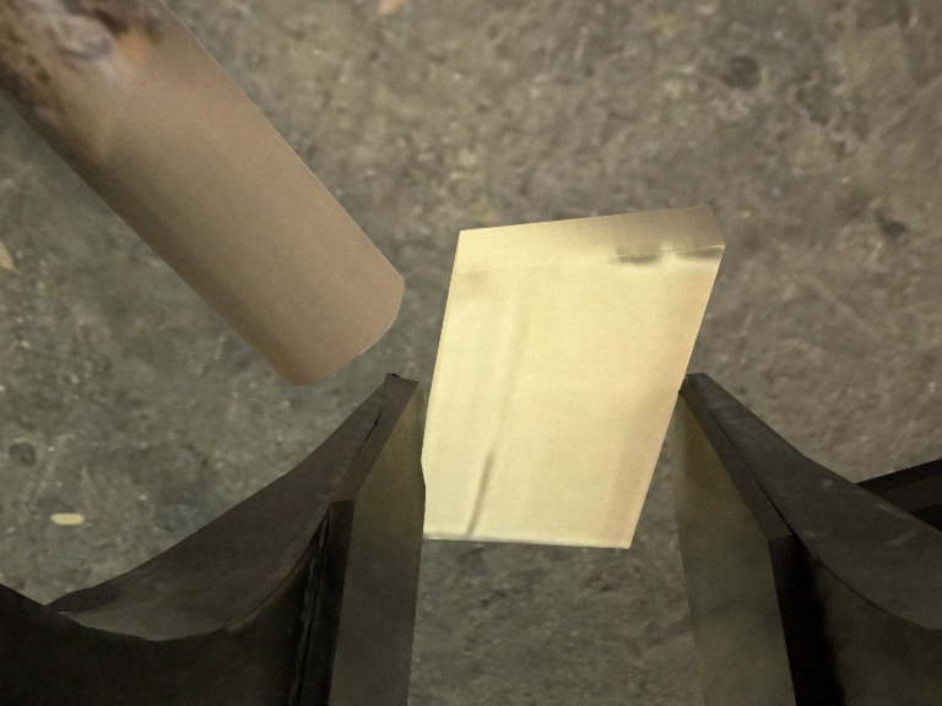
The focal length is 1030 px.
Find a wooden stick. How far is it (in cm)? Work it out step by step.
Pixel: (161, 119)
Edges: (131, 228), (254, 104)
Apparent size = sqrt((254 - 131)**2 + (228 - 104)**2) = 175 px
Physical size ~ 3.8 cm
Distance = focal length * physical size / apparent size = 1030 * 3.8 / 175 = 22.4 cm
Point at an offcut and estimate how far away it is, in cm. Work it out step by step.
Pixel: (552, 336)
Edges: (438, 348), (678, 392)
Apparent size = sqrt((678 - 438)**2 + (392 - 348)**2) = 244 px
Physical size ~ 3.3 cm
Distance = focal length * physical size / apparent size = 1030 * 3.3 / 244 = 13.9 cm
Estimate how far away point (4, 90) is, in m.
0.210
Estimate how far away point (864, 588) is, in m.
0.073
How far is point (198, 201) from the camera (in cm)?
21.8
